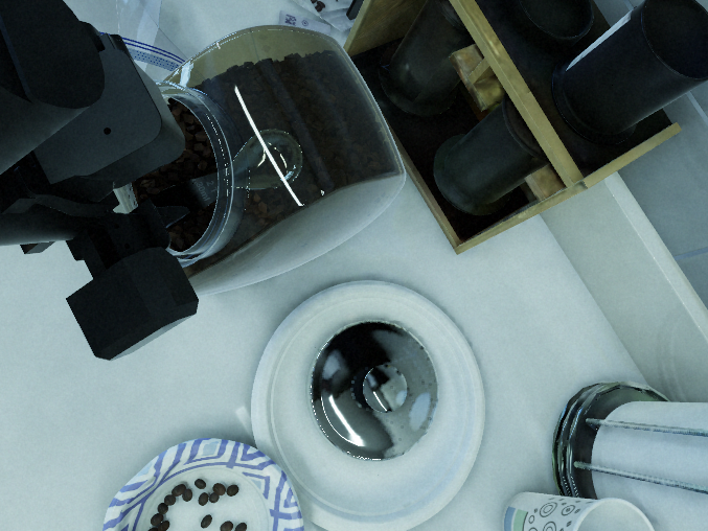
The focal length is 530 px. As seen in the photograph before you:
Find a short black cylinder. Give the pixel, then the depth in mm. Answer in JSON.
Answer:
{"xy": [569, 16], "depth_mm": 422}

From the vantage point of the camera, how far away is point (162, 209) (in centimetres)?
32.3

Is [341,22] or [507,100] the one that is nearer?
[507,100]

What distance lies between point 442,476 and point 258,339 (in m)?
0.214

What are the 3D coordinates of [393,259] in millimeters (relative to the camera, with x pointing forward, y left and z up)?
(546, -41, 6)

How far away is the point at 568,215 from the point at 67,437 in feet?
1.732

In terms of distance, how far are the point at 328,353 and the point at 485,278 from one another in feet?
0.657

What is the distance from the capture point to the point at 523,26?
0.401m

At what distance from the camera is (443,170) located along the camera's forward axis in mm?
542

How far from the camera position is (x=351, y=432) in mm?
475

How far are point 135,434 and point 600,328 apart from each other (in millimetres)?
497

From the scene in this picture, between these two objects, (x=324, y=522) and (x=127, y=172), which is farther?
(x=324, y=522)

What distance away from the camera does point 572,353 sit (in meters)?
0.585

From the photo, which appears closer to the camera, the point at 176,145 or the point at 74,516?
the point at 176,145

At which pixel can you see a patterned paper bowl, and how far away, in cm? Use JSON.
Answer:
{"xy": [253, 500], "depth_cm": 45.3}

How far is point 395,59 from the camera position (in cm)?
53.3

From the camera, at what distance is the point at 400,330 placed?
0.511 metres

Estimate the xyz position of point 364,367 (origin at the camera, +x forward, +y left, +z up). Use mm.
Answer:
(490, -10, -94)

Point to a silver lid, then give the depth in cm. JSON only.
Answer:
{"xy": [385, 397], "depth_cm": 46.6}

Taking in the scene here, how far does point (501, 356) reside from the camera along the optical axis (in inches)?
21.98
